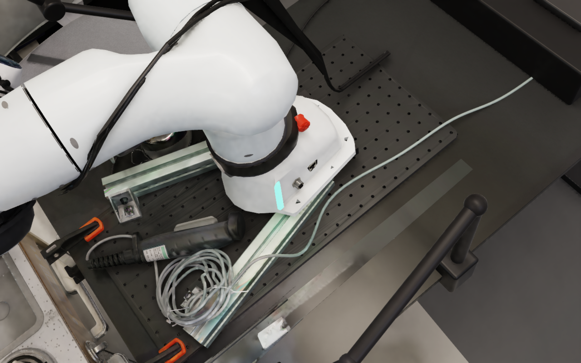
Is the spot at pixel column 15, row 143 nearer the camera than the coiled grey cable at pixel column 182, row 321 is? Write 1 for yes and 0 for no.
1
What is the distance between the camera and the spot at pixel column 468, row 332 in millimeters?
About 1553 mm from the camera.
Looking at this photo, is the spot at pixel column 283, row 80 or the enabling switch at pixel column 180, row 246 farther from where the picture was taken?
The enabling switch at pixel column 180, row 246 is more distant.
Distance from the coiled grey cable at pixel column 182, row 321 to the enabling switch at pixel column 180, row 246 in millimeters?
It comes to 138 mm.
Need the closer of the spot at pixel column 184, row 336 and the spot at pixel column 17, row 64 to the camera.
The spot at pixel column 184, row 336, by the look of it.
